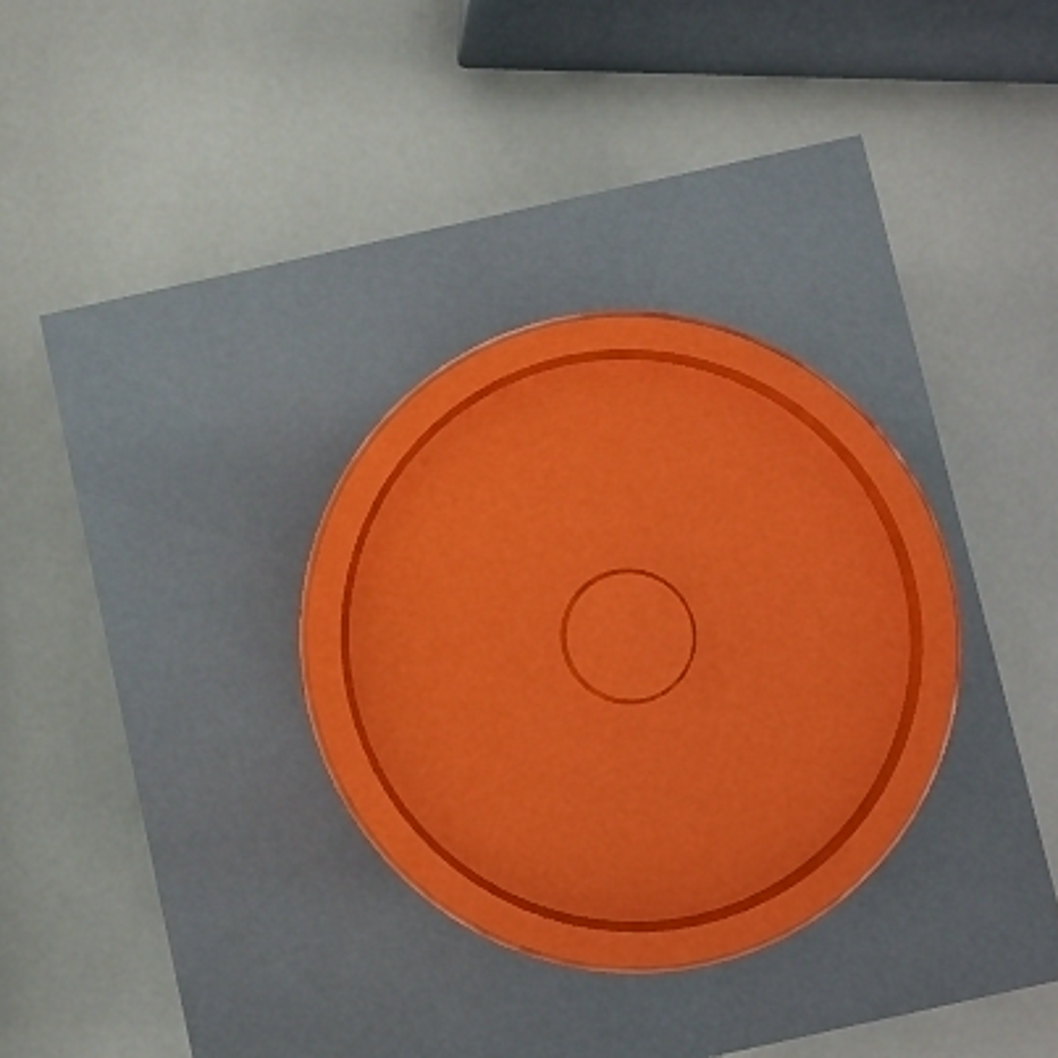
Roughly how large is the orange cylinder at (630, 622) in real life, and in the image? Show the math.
Actual size ≈ 4.8 cm
Endpoints: (630, 312), (630, 973)
Size in pixels = 973 − 312 = 661 px
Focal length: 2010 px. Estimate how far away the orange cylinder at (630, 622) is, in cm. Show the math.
Depth = focal length × actual size ÷ size in pixels = 2010 × 4.8 ÷ 661 = 14.6 cm
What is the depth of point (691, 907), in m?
0.15
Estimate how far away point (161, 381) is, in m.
0.22
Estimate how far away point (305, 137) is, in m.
0.30
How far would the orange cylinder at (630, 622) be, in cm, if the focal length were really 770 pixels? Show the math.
Depth = focal length × actual size ÷ size in pixels = 770 × 4.8 ÷ 661 = 5.6 cm
